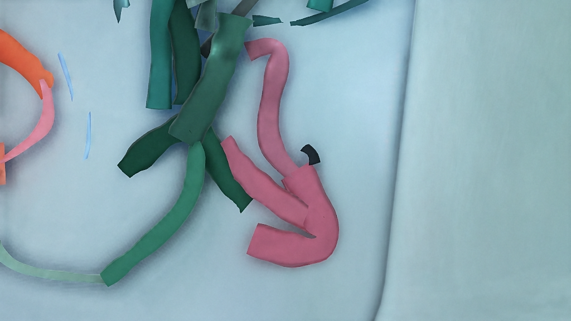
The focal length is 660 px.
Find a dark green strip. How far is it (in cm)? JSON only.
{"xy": [180, 39], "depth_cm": 26.6}
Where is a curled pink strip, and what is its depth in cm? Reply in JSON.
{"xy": [315, 219], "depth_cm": 25.5}
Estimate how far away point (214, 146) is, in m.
0.26
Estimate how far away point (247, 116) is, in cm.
26.8
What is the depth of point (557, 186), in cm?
12.2
